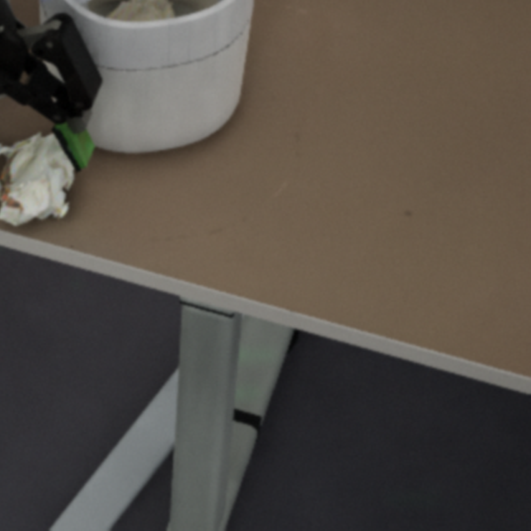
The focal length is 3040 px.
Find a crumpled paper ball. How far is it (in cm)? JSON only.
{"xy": [23, 177], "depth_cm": 197.9}
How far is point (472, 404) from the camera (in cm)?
294.2
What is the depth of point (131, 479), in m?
2.89
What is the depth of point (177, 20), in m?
1.90
